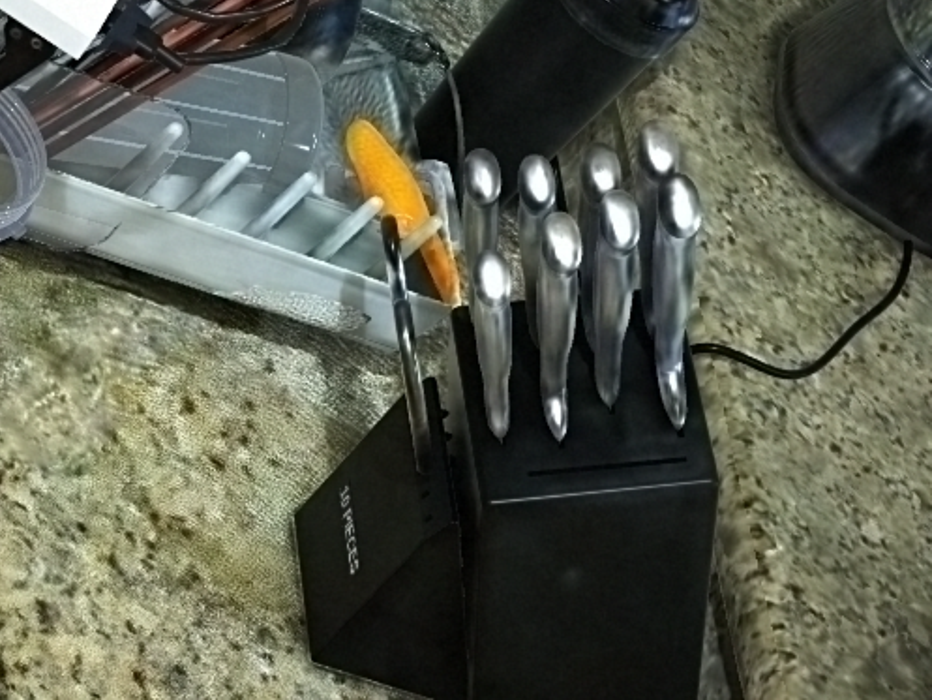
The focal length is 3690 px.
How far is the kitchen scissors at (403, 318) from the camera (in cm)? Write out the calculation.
Real size: about 12.3 cm
Endpoints: (387, 214), (427, 474)
Size in pixels = sqrt((427 - 387)^2 + (474 - 214)^2) = 263 px
Distance from the camera = focal length * real size / size in pixels = 3690 * 12.3 / 263 = 172.6 cm
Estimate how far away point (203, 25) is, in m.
1.752
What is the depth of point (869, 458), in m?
1.978
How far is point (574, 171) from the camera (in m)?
2.182
